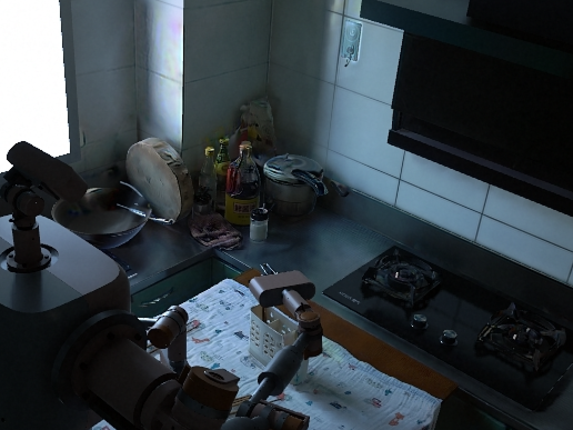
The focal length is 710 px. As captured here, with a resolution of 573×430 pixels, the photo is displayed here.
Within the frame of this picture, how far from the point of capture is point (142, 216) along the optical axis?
2.44 meters

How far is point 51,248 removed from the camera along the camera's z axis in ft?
3.94

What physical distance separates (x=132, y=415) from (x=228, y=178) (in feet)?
5.16

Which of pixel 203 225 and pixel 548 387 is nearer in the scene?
pixel 548 387

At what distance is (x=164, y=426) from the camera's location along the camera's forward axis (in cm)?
97.2

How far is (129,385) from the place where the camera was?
1011mm

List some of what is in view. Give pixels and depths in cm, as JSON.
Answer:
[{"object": "pressure cooker", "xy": [284, 185], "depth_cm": 261.2}, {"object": "round chopping block", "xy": [166, 180], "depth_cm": 243.7}, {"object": "rag", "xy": [204, 233], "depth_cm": 250.5}]

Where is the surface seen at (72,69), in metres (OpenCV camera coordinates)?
(-0.713, -0.485, 2.404)

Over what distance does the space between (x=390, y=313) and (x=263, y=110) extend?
0.97m

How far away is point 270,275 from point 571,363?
37.80 inches

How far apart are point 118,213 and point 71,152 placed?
27.3 centimetres

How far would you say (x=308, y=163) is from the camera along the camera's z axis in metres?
2.68

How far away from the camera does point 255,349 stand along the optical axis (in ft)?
6.34

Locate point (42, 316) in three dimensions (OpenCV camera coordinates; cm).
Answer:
(-35.3, 14.6, 103.5)

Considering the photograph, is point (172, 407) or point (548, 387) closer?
point (172, 407)

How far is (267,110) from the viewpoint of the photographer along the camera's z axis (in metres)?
2.71

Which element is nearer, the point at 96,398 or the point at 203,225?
the point at 96,398

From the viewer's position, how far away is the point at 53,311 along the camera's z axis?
3.426 ft
